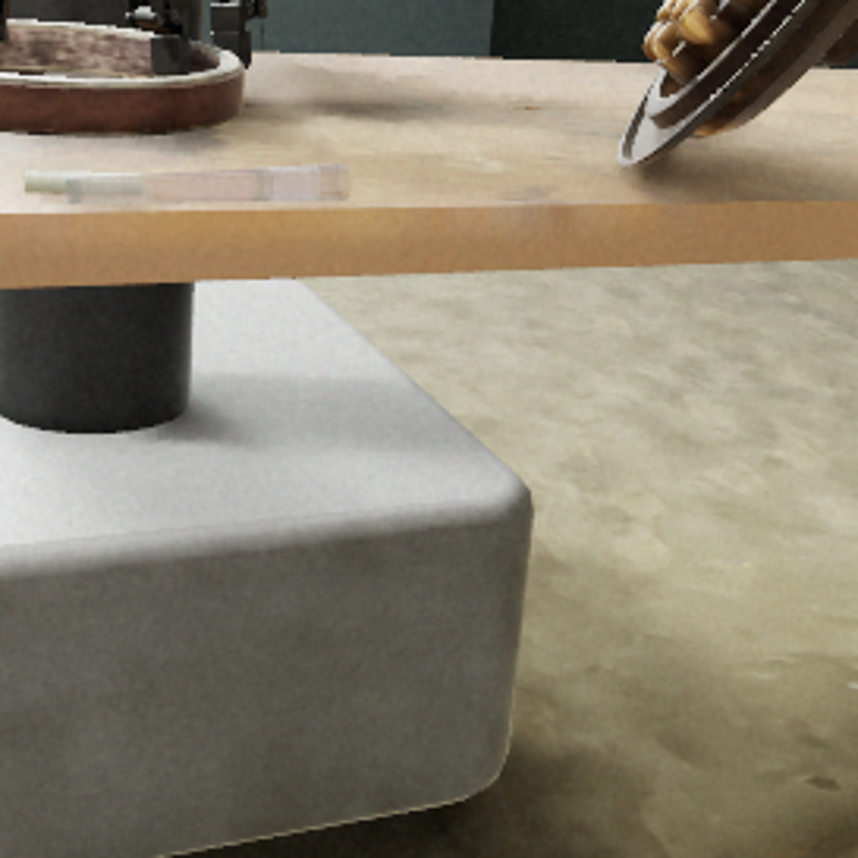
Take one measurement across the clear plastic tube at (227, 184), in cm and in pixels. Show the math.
Real size ≈ 10.1 cm
Endpoints: (66, 188), (351, 181)
Apparent size = √((351 - 66)² + (188 - 181)²) = 285 px
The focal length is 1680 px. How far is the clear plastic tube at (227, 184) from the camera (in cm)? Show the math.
Distance from the camera = focal length × real size / apparent size = 1680 × 10.1 / 285 = 59.5 cm
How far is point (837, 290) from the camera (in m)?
2.562
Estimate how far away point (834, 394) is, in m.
2.086
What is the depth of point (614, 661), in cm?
137.3
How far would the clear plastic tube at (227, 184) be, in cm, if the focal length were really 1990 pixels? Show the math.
Distance from the camera = focal length × real size / apparent size = 1990 × 10.1 / 285 = 70.5 cm
